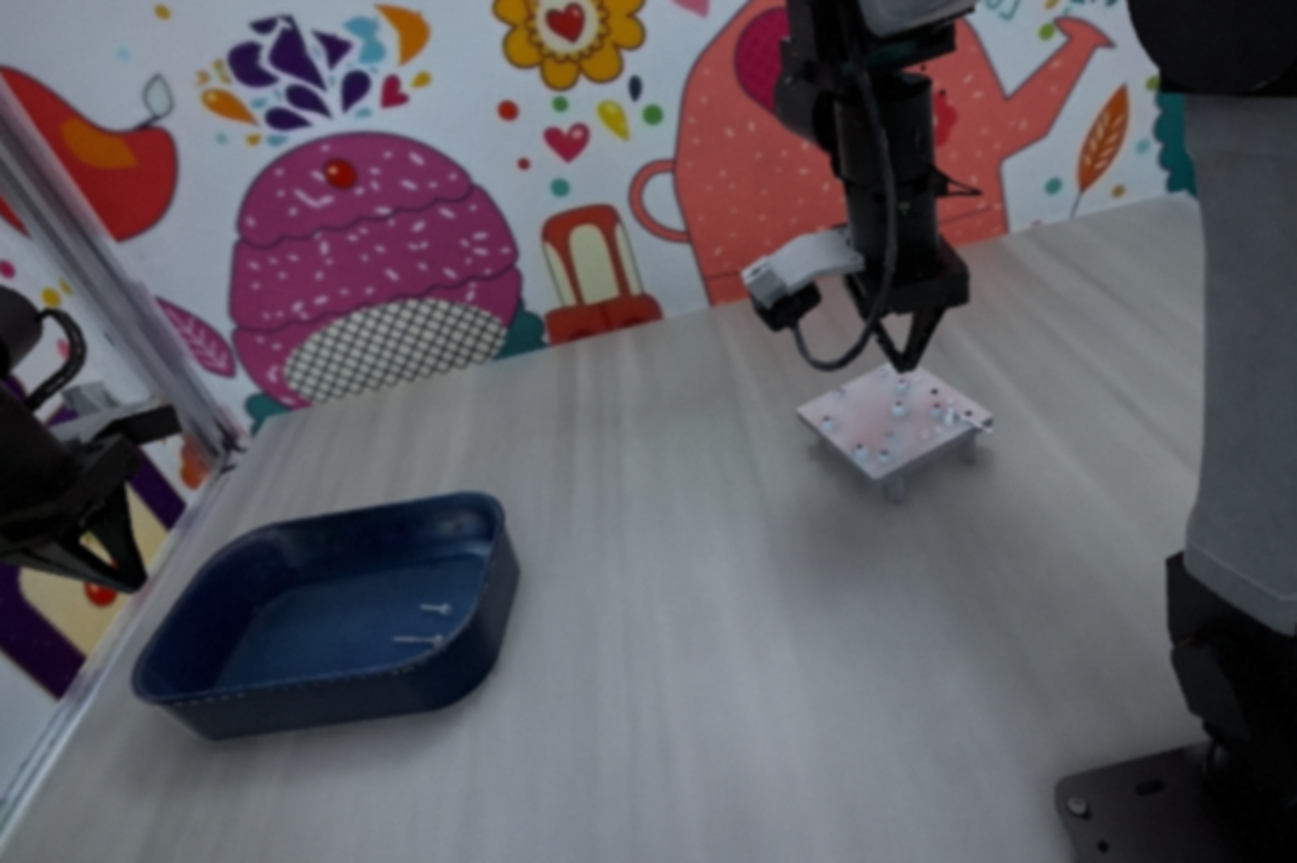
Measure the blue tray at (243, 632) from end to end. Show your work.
Physical size ≈ 26.1 cm
Endpoints: (140, 652), (515, 590)
Size in pixels = sqrt((515 - 140)^2 + (652 - 590)^2) = 380 px
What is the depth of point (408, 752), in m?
0.518
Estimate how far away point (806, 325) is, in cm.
85.0
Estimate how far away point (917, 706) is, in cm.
47.4
